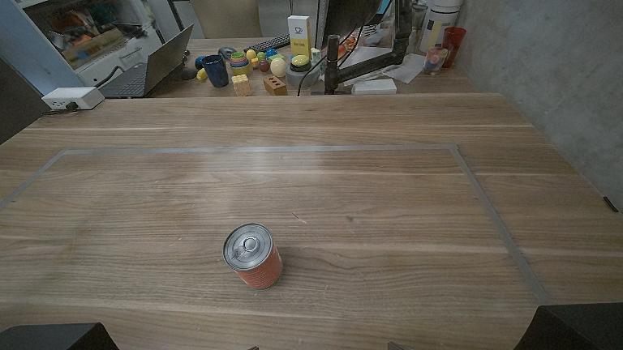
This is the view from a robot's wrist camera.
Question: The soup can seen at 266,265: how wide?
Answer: Around 62 millimeters

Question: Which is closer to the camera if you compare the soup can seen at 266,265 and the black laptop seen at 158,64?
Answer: The soup can

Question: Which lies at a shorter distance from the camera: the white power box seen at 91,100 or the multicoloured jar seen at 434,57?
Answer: The white power box

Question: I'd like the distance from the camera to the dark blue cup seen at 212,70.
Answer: Around 857 millimeters

